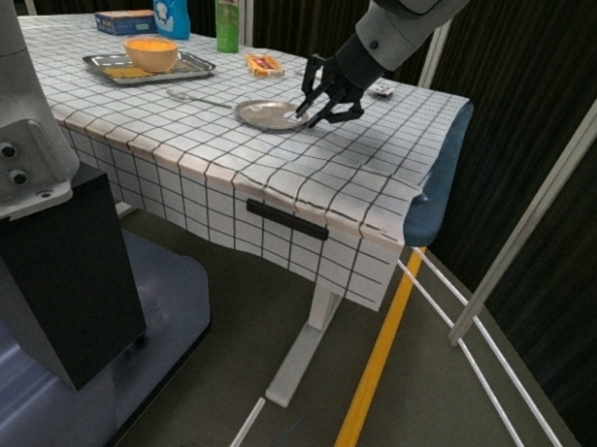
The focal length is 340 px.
Depth to the spot at pixel [587, 16], please.
Approx. 701 mm
How far into the scene is the silver plate seen at [270, 119], counting from the camera?
Approx. 649 mm
Let me know the depth of the silver metal tray seen at [187, 62].
Approx. 894 mm
The spot at pixel [550, 364] is how far from the camera?
Approx. 804 mm
Which lies at the greater depth: the spot at pixel [476, 179] or the spot at pixel [242, 211]?
The spot at pixel [476, 179]
